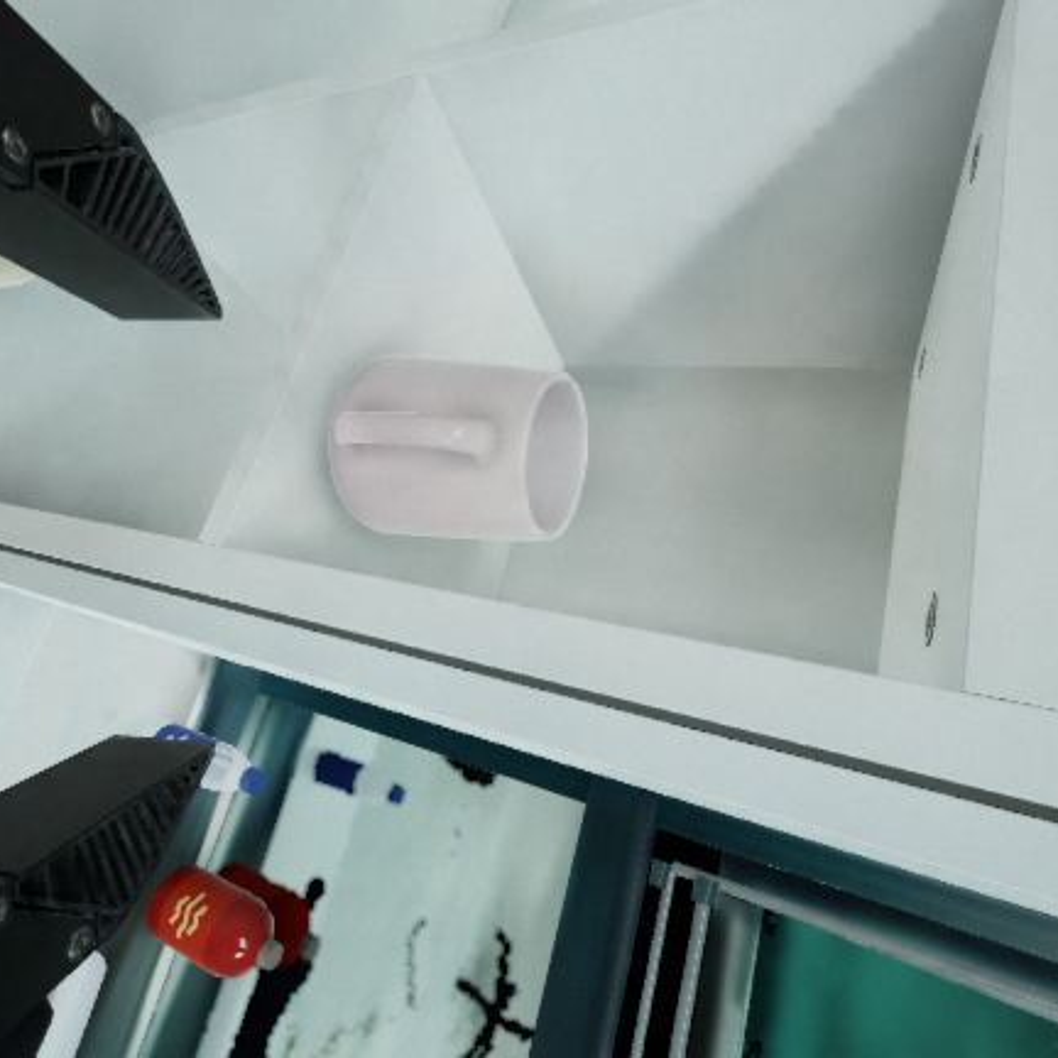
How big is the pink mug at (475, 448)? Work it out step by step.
True span ≈ 12.0 cm
Edges: (328, 439), (587, 456)
Apparent span = √((587 - 328)² + (456 - 439)²) = 260 px
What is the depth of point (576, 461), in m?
0.32
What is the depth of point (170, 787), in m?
0.15
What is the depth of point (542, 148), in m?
0.35
